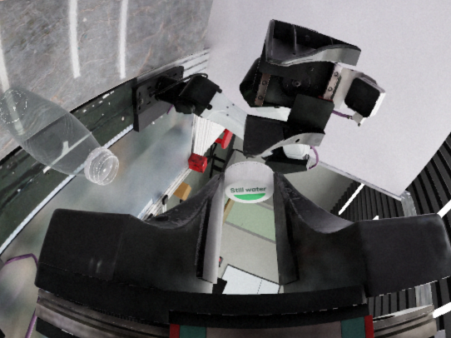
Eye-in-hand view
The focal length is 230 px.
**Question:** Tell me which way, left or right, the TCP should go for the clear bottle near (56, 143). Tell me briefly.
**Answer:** Left, I think.

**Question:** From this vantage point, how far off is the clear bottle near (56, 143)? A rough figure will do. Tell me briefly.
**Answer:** Approximately 0.15 meters.

